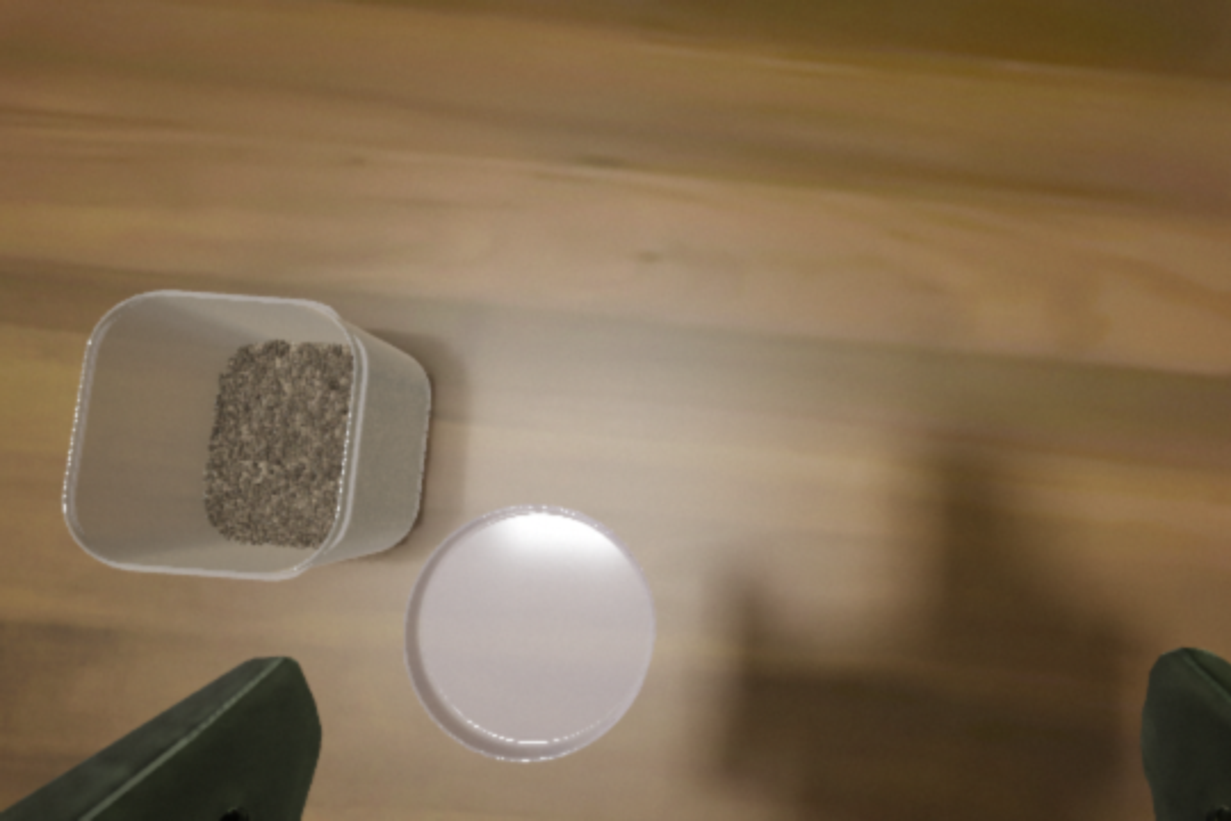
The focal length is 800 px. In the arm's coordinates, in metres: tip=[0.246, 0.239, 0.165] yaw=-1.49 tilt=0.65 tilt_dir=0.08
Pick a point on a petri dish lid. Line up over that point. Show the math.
Petri dish lid: pixel (552, 612)
Where the gripper would land: (728, 551)
Error right in the picture ≈ -0.067 m
Error up in the picture ≈ -0.022 m
Picture right, in the arm's axes = (cos(yaw), sin(yaw)) = (cos(-1.49), sin(-1.49)) = (0.081, -0.997)
Picture up, in the arm's axes = (-sin(yaw), cos(yaw)) = (0.997, 0.081)
Move = error right × picture right + error up × picture up = -0.067 × (0.081, -0.997) + (-0.022) × (0.997, 0.081) = (-0.027, 0.065) m
Target = tip + move = (0.246, 0.239) + (-0.027, 0.065) = (0.219, 0.304) m
Distance to move = √((-0.027)² + 0.065²) = 0.070 m
Lined up before moving (within 0.02 m)? 0.070 ≥ 0.02, so no
